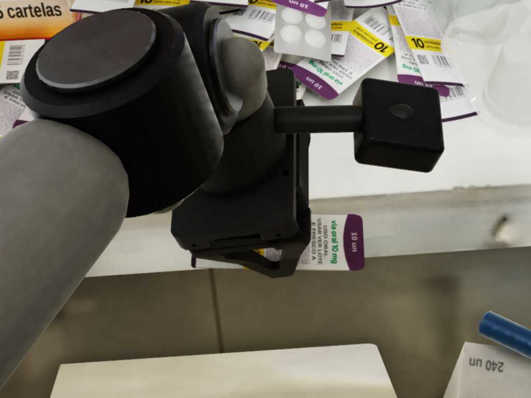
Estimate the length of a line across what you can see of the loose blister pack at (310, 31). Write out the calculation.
Actual size ≈ 4.2 cm
Opposite edges: (274, 31), (331, 31)
Size in the image = 331 - 274 = 57 px
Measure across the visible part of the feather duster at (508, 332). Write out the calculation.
Actual size ≈ 1.6 cm
Opposite edges: (503, 345), (513, 322)
Size in the image = √((513 - 503)² + (345 - 322)²) = 25 px
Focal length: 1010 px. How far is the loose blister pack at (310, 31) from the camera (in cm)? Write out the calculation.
Distance = focal length · actual size / size in the image = 1010 · 4.2 / 57 = 74.4 cm
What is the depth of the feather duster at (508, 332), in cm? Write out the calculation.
Distance = focal length · actual size / size in the image = 1010 · 1.6 / 25 = 64.6 cm
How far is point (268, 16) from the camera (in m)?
0.716
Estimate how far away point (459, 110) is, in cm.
71.1
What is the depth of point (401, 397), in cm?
73.6
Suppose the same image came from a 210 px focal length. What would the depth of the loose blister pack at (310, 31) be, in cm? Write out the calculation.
Distance = focal length · actual size / size in the image = 210 · 4.2 / 57 = 15.5 cm
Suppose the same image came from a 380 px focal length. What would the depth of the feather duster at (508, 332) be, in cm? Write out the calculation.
Distance = focal length · actual size / size in the image = 380 · 1.6 / 25 = 24.3 cm
